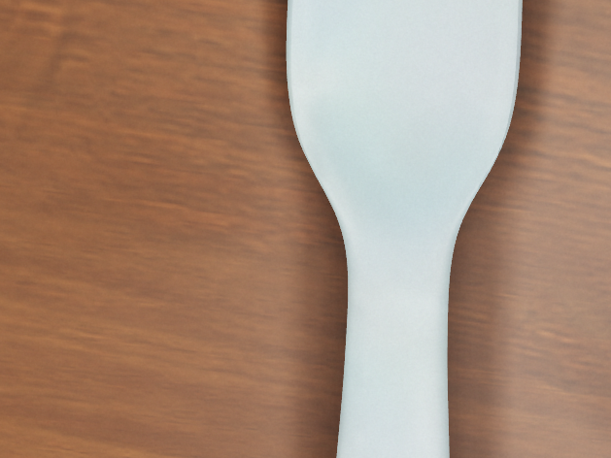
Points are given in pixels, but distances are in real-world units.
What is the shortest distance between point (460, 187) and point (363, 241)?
13mm

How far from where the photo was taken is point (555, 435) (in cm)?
16.9

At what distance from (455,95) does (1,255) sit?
0.197 feet

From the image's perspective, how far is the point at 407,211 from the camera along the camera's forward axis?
0.460 feet

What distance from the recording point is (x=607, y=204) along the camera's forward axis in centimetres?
14.9

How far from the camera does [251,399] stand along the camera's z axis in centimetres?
16.6

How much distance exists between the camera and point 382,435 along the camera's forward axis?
15.4 centimetres

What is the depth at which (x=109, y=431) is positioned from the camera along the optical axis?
17.0cm

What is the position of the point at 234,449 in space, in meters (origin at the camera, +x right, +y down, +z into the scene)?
(-0.010, 0.031, 0.171)

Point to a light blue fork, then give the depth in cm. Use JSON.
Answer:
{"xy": [409, 27], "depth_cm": 13.4}

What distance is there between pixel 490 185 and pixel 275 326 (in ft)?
0.110

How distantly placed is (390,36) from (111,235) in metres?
0.044

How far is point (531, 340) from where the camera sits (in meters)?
0.160

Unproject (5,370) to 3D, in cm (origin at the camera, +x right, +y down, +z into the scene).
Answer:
(-4.0, 1.9, 16.4)

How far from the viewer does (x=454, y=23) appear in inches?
5.25
